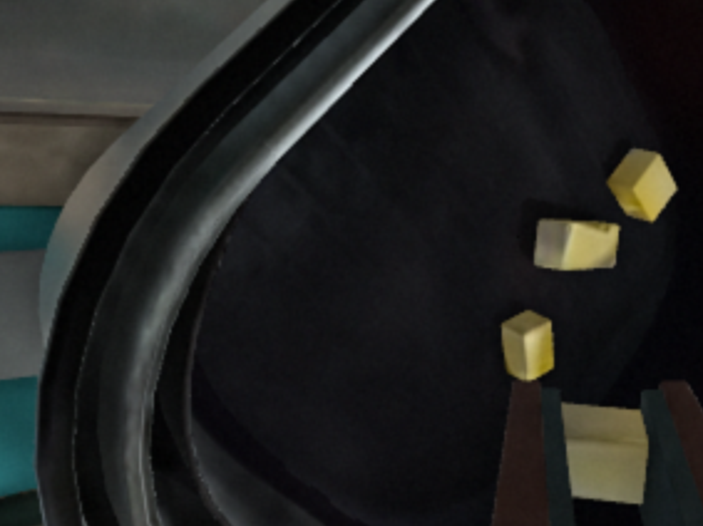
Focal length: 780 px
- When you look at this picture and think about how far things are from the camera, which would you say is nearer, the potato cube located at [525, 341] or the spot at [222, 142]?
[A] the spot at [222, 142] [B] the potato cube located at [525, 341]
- [A] the spot at [222, 142]
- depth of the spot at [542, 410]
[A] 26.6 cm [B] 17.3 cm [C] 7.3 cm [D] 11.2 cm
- [D] 11.2 cm
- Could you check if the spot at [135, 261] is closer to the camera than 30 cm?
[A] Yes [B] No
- [A] Yes
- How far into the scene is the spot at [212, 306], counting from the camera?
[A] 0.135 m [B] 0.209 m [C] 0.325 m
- [B] 0.209 m
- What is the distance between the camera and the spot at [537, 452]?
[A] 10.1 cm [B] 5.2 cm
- [A] 10.1 cm
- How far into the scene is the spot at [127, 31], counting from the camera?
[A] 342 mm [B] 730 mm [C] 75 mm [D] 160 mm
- [A] 342 mm
